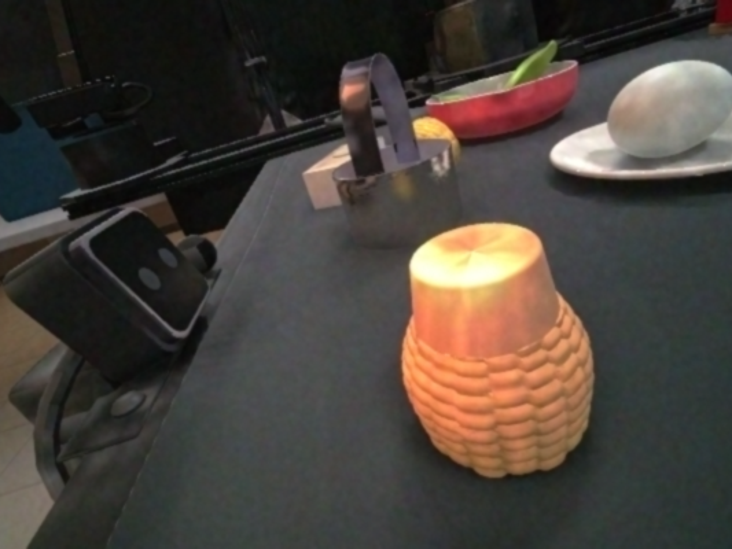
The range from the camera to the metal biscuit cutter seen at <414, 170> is 6.1 inches.
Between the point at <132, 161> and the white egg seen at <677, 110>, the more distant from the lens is the point at <132, 161>.
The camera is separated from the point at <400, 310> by 5.0 inches.
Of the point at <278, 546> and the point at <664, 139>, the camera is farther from the point at <664, 139>.
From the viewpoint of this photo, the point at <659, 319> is 3.6 inches away.
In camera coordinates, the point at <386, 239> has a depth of 6.7 inches.
